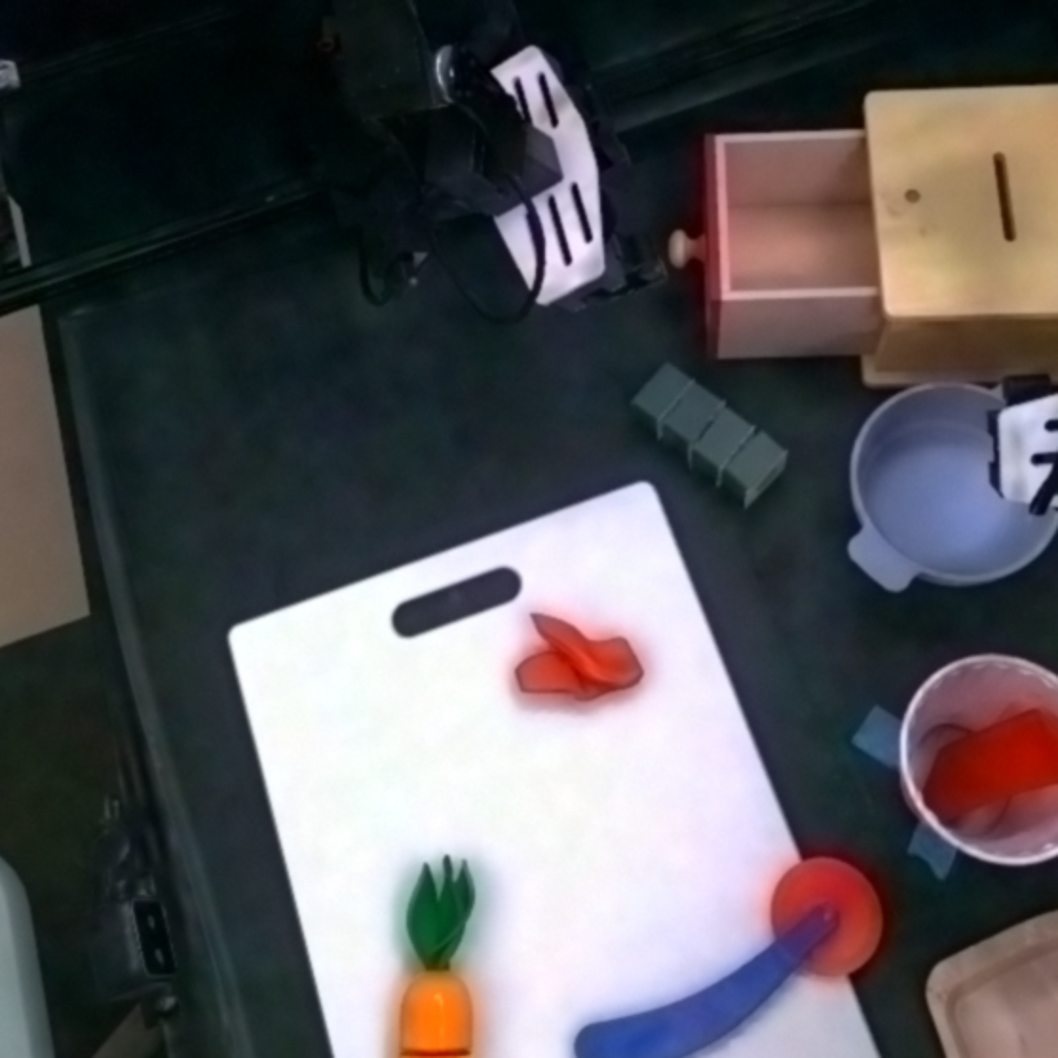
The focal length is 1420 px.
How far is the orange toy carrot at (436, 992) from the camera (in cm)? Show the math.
Actual size ≈ 8.2 cm
Opposite edges: (436, 889), (436, 1053)
Apparent size = 1053 − 889 = 164 px
Distance = focal length × actual size / apparent size = 1420 × 8.2 / 164 = 71.0 cm
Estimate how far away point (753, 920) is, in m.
0.77
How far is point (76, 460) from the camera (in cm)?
92.0
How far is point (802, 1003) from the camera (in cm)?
75.6
